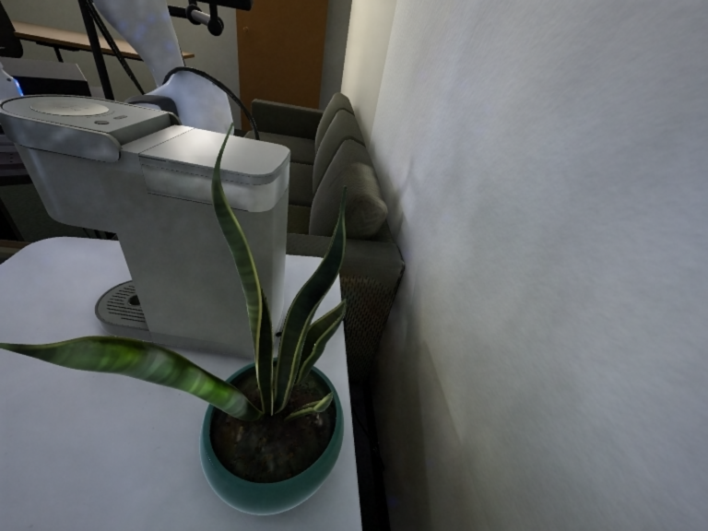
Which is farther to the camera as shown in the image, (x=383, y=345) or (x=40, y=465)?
(x=383, y=345)

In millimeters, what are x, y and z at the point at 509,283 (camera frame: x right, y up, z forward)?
(215, -25, 418)

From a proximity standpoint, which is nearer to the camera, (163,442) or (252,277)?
(252,277)

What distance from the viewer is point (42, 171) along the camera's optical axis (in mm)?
300

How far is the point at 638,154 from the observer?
0.267 meters

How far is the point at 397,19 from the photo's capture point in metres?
1.155

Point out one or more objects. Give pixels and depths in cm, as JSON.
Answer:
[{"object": "green plant", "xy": [275, 417], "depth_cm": 31.2}]

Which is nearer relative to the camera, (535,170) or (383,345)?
(535,170)

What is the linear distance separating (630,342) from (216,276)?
422mm

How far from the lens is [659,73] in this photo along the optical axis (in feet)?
0.840

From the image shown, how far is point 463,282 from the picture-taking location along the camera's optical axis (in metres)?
0.537

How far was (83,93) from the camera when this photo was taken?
1.086 metres

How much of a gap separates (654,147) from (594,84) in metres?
0.107

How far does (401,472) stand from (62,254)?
0.871 metres

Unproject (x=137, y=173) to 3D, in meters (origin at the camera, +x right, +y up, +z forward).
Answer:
(-0.210, 0.089, 0.294)

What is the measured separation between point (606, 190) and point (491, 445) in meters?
0.357

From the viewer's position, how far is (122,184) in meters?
0.302

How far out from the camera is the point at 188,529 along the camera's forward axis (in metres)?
0.299
